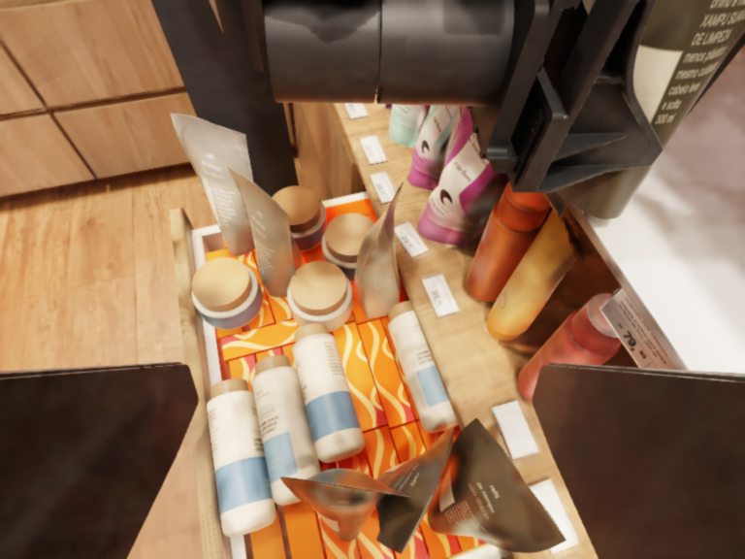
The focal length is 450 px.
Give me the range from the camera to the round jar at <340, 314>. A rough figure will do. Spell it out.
sixty-one centimetres
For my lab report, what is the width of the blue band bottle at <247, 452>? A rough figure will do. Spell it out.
six centimetres
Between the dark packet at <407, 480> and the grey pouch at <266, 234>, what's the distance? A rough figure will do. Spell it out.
thirty-two centimetres
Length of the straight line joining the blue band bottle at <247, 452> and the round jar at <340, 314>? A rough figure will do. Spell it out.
twenty centimetres
